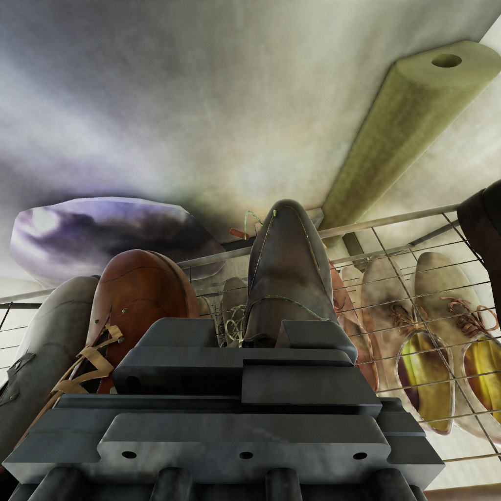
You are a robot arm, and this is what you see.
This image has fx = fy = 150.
Work out where to send the fingers, relative to themselves, to reach the rolled mat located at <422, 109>. In cm, please. Reply in plain English. -> About 28.5 centimetres to the right, 27.0 centimetres up and 19.7 centimetres forward.
can u tell if the shoe rack located at <432, 212> is left or right of gripper
Answer in a sentence. -> That's right.
How far is it, along the gripper's heading, from the fingertips to the shoe rack located at <432, 212> (cm)? Tell me briefly. -> 12.9 centimetres ahead.
